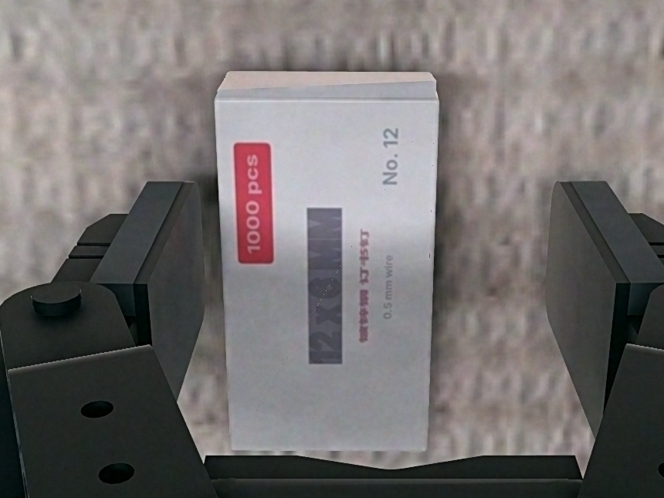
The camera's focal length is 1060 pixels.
Query: Let me know the depth of the spot at pixel [234, 148]. (Unit: centimetres) Number only.
Result: 14.3
Query: In this picture, how far from the camera is the spot at pixel [293, 419] in centimetres? Number only.
Result: 16.0
Query: What is the distance between the camera and the spot at pixel [275, 201] in centimetres? Number only.
Result: 14.6
Query: Find the distance between the spot at pixel [647, 62] and the camera. (Unit: centimetres) Number only.
Result: 15.4
